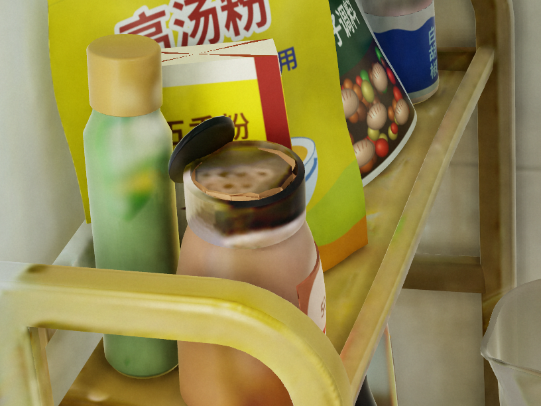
Estimate depth: the surface at (300, 230).

0.647m

What distance is the surface at (174, 129) from the camera at?

0.683m

What depth does the camera see the blue label shaker at (402, 42) at?

0.904m

If you measured from the camera, how much farther would the surface at (448, 56) be than the surface at (289, 118)?

0.220m

Estimate how far from the lens the surface at (498, 7) is.

0.936m

When you look at this picture and think about how far things are from the camera, which would you say is nearer, the surface at (203, 205) or the surface at (429, 173)?

the surface at (203, 205)

Can you measure the surface at (174, 129) to the blue label shaker at (402, 42)?

0.255m

